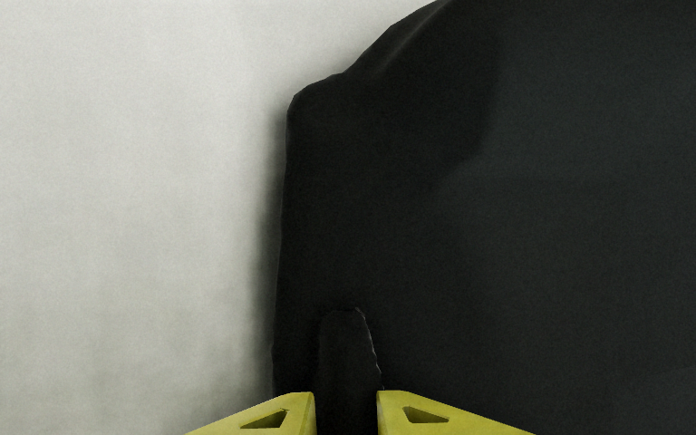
the point at x=436, y=327 range from camera (centimeters): 10.8
lens-to-point at x=162, y=292 distance (centimeters): 10.8
the point at x=375, y=256 depth value (centimeters): 10.4
the point at x=44, y=391 camera distance (centimeters): 9.5
